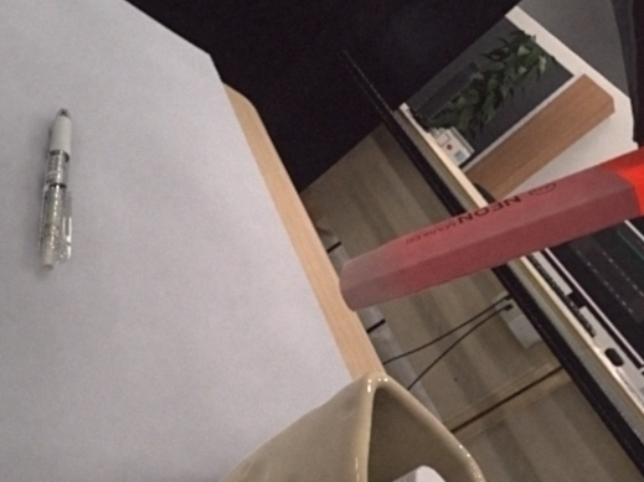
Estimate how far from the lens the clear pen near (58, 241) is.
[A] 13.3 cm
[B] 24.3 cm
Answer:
[B] 24.3 cm
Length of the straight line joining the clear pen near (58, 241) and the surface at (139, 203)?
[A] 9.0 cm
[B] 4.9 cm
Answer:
[A] 9.0 cm
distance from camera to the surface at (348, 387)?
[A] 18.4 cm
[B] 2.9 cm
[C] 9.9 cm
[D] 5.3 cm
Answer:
[A] 18.4 cm
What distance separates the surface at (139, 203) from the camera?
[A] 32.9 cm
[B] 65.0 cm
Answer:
[A] 32.9 cm
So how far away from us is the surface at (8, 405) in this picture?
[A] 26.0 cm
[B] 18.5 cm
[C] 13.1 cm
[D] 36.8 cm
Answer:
[B] 18.5 cm
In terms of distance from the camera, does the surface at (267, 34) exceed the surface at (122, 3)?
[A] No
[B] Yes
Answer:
[B] Yes
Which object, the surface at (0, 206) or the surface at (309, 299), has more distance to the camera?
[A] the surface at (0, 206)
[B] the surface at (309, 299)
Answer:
[B] the surface at (309, 299)
